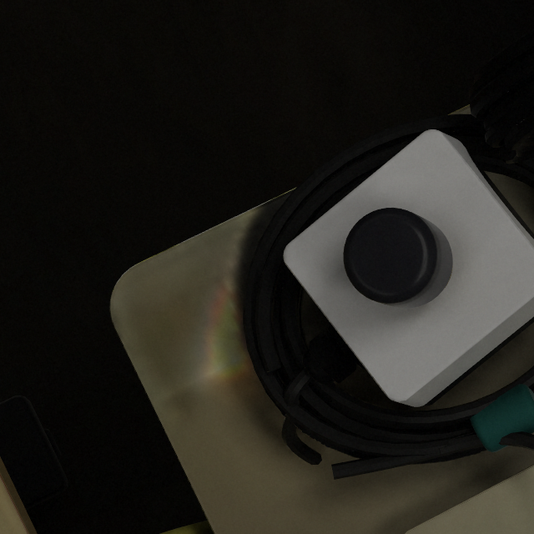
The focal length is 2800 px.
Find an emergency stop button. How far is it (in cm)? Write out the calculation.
Pixel: (462, 284)
Opposite edges: (339, 202), (475, 369)
Apparent size = sqrt((475 - 339)**2 + (369 - 202)**2) = 215 px
Physical size ~ 8.2 cm
Depth = focal length * physical size / apparent size = 2800 * 8.2 / 215 = 106.8 cm
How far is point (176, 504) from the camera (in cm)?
192.0
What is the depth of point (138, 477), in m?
1.922
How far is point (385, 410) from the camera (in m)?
1.078
